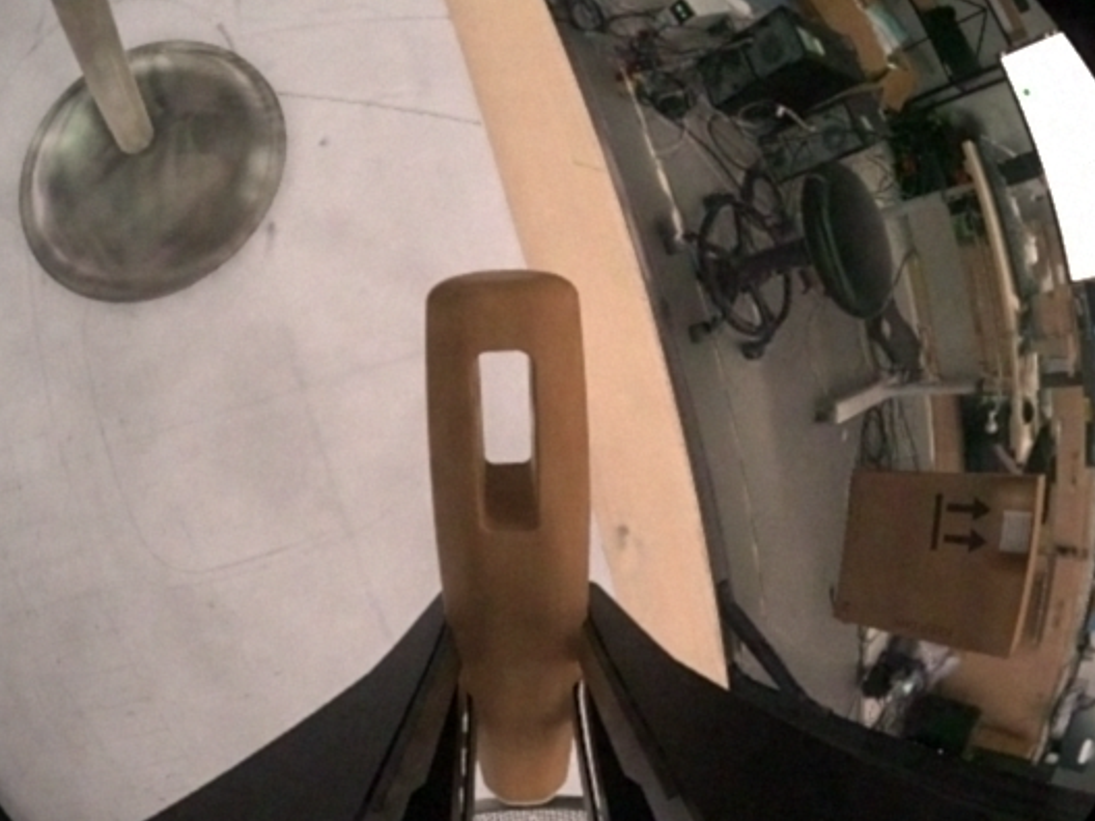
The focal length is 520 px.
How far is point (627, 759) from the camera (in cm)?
4.4
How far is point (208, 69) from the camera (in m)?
0.198
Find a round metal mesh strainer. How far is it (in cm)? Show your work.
Position in the image: (517, 678)
Endpoints: (439, 572), (588, 565)
Size in the image = √((588 - 439)² + (572 - 565)²) = 149 px
Actual size ≈ 2.1 cm
Depth = focal length · actual size / size in the image = 520 · 2.1 / 149 = 7.3 cm
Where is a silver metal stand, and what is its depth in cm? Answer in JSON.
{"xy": [139, 171], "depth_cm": 17.8}
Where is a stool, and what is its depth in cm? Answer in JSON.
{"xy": [840, 214], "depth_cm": 77.3}
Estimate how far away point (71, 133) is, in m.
0.164
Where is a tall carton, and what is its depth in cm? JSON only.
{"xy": [948, 575], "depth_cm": 103.1}
